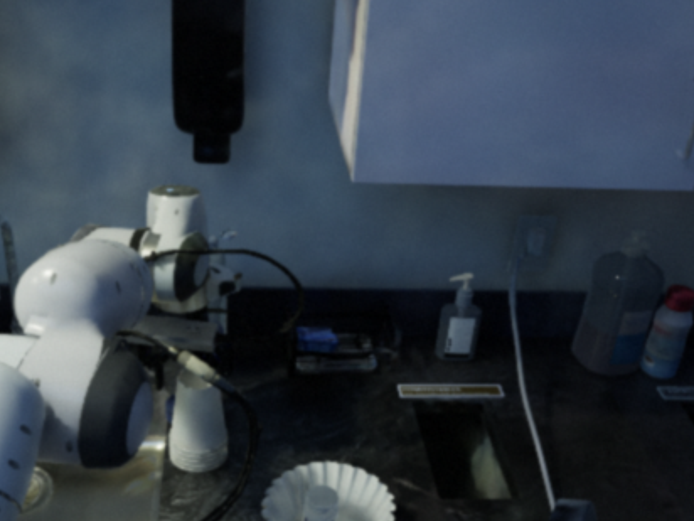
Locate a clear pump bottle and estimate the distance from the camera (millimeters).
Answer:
[460, 312], 1539 millimeters

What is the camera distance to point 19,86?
1364 millimetres

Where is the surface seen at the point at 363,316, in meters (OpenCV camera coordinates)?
(0.029, 0.102, 1.587)

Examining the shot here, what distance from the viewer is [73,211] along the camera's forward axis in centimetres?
147.3

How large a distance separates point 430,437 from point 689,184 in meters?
0.698

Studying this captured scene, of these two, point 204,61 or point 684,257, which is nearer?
point 204,61

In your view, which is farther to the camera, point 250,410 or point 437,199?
point 437,199

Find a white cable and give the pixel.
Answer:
(534, 245)

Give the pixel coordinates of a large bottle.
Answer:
(627, 280)

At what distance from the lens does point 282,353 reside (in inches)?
61.64

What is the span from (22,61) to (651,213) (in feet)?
3.631

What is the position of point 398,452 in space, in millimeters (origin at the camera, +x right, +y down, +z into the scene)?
(80, 300, 1351)

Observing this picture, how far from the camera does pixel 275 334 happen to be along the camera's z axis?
1.200 metres

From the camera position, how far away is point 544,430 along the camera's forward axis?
1.431 m

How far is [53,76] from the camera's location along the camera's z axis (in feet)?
4.470

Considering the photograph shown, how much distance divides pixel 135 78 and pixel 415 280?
613mm

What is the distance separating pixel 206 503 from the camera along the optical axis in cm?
121.7

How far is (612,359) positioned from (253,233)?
0.678 meters

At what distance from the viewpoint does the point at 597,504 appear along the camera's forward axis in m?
1.286

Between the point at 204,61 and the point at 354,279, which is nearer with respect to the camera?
the point at 204,61
